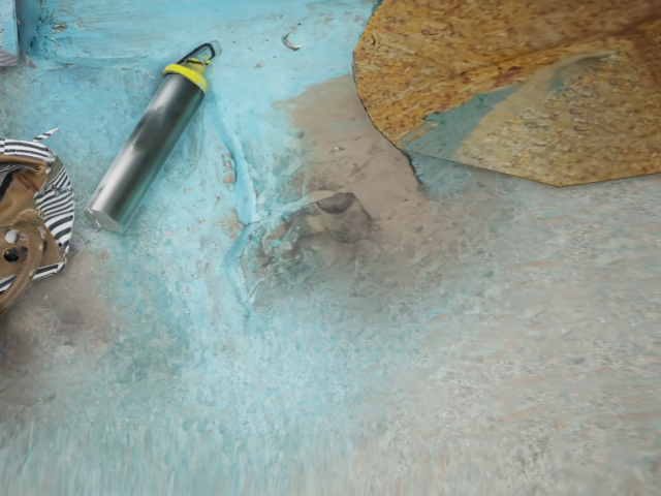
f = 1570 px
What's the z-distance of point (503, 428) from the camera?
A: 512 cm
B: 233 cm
B: 233 cm
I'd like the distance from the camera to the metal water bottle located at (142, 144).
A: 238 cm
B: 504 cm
A: 238 cm
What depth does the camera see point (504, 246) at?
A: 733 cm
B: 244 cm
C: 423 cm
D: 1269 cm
B: 244 cm
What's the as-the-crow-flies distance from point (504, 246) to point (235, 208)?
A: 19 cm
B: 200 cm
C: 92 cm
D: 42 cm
D: 42 cm
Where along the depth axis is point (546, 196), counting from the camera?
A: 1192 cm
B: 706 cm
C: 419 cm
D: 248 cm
D: 248 cm
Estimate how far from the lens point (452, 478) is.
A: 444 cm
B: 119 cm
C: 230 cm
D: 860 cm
C: 230 cm
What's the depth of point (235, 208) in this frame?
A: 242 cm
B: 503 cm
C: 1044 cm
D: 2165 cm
A: 242 cm
